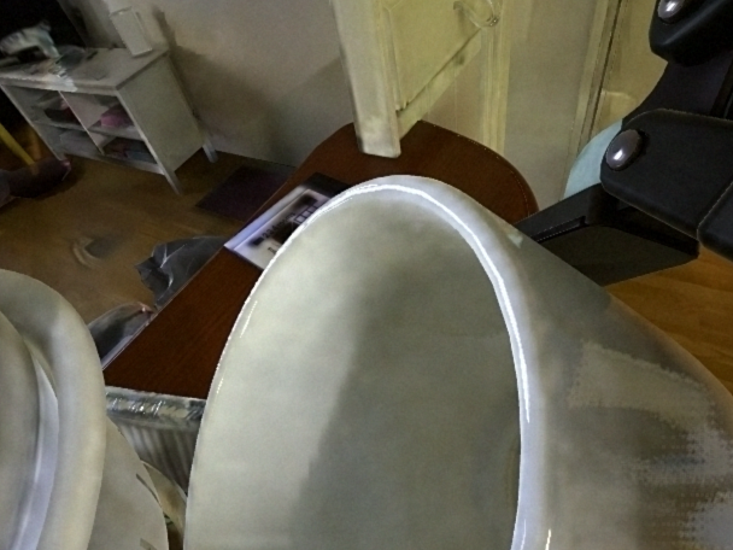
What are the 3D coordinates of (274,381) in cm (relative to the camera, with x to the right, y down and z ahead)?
(-2.2, 2.5, 10.2)

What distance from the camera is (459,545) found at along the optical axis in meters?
0.12

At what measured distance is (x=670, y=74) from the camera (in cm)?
6.9

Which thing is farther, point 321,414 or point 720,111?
point 321,414

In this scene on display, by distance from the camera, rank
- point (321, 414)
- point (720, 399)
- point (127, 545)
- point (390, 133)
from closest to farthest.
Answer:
point (720, 399) → point (321, 414) → point (127, 545) → point (390, 133)

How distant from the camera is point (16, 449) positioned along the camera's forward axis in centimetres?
11.7

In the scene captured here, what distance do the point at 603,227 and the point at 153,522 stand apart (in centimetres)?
20.7

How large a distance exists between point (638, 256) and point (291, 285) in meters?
0.06

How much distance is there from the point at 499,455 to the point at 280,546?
0.07 metres

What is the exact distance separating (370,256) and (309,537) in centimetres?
6.3

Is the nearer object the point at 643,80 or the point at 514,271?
the point at 514,271

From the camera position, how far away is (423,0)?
43.6cm

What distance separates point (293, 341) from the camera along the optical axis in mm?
102

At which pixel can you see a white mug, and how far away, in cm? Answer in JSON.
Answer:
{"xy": [368, 460], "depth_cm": 11.5}

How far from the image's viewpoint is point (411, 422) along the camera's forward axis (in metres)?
0.12

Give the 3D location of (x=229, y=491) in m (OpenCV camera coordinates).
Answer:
(-0.029, 0.046, 0.090)

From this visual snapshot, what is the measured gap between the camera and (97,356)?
0.15m

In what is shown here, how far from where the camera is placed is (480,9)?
53.7 cm
